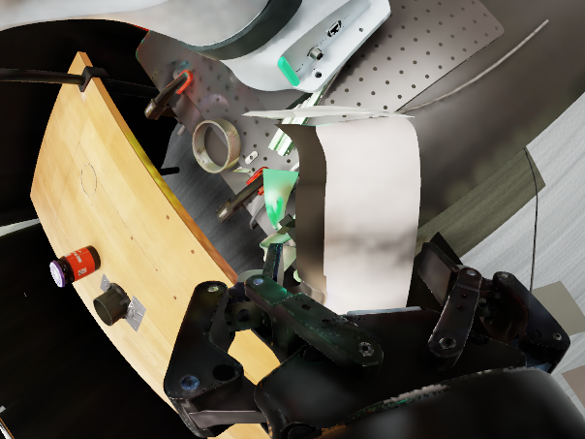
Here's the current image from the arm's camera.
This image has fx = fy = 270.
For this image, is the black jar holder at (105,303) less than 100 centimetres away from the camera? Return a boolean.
true

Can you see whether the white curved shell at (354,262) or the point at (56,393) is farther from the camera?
the point at (56,393)

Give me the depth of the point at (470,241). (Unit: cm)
109.0 centimetres

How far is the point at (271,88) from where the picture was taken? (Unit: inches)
12.2 inches

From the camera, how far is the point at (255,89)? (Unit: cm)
32.1 centimetres

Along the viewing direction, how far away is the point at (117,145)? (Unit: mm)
469 millimetres

